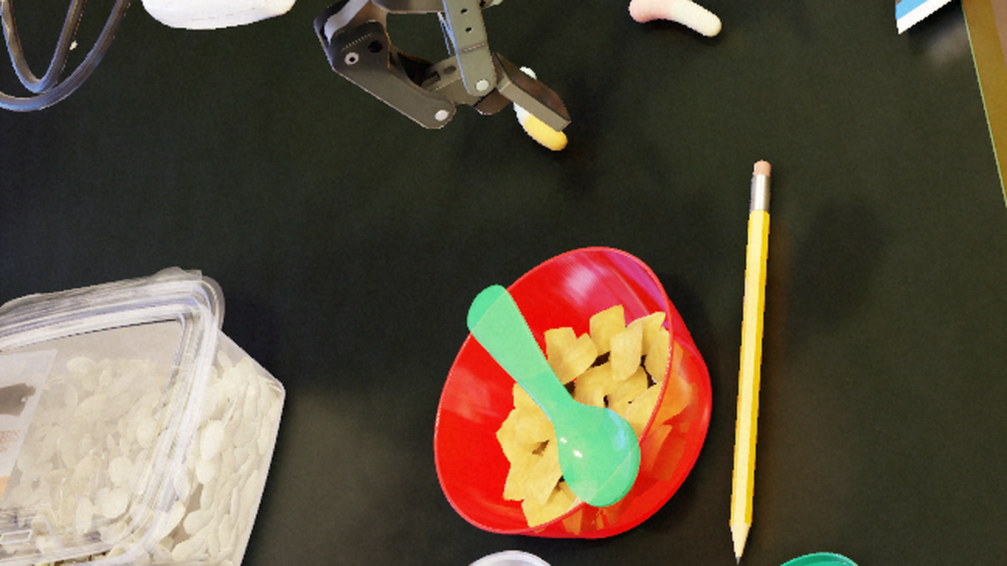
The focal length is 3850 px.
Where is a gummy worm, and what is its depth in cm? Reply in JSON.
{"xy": [685, 13], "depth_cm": 161.9}
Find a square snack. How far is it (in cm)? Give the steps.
Position in the image: (624, 362)
Edges: (626, 330), (626, 379)
Size in pixels = 379 - 330 = 49 px
Real size ≈ 2.0 cm
Distance from the camera = focal length * real size / size in pixels = 3850 * 2.0 / 49 = 157.1 cm
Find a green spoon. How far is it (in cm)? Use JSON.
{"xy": [613, 456], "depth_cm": 146.5}
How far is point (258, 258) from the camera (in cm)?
175.9
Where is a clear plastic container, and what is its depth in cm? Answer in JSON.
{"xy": [241, 458], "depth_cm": 166.6}
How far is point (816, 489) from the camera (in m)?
1.46
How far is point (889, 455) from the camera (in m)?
1.44
